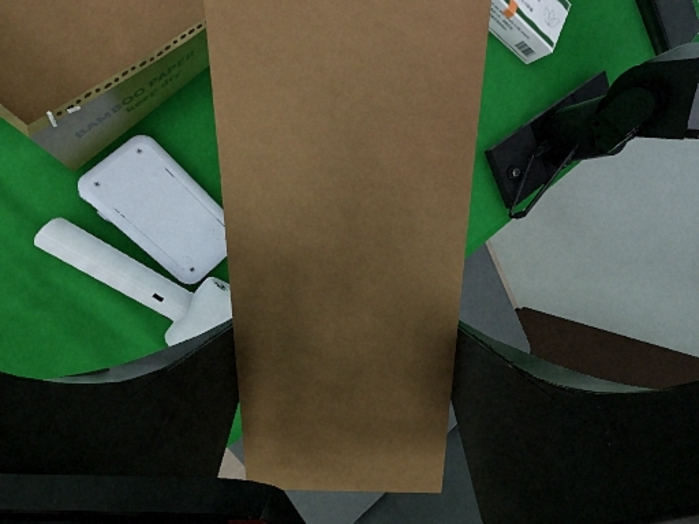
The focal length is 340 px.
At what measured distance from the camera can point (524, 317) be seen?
131.9 cm

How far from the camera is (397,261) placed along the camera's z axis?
0.114 m

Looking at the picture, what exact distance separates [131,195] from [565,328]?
1329 mm

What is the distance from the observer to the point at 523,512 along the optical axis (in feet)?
0.268

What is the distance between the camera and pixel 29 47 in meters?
0.227

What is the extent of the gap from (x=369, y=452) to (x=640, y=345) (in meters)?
1.208

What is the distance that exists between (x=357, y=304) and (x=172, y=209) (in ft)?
0.678

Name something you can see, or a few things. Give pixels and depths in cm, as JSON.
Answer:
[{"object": "long brown cardboard box", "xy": [328, 405], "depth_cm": 12.9}]

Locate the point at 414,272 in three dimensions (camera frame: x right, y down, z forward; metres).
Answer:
(0.022, 0.003, 0.115)

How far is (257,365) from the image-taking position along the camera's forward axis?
0.125 metres

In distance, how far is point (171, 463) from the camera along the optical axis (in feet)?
0.279

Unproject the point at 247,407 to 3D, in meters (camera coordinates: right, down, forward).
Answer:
(-0.039, 0.056, 0.130)

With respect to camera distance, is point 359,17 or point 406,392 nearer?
point 359,17

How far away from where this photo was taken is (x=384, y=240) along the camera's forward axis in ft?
0.367

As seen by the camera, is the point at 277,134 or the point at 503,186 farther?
the point at 503,186

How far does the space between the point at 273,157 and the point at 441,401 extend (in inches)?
4.17

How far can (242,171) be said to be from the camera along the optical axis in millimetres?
106

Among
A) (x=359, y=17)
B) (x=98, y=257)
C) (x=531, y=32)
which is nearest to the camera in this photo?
(x=359, y=17)
